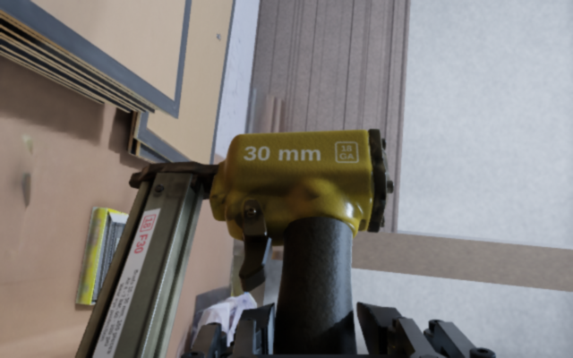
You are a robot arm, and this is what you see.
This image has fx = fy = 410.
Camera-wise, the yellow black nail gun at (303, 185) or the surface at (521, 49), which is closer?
yellow black nail gun at (303, 185)
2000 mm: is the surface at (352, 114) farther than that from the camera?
no
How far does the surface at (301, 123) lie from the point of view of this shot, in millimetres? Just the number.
1200
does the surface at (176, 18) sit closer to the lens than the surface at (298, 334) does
no
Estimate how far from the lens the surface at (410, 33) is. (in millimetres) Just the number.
1884
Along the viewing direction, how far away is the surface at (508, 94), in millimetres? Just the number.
1777
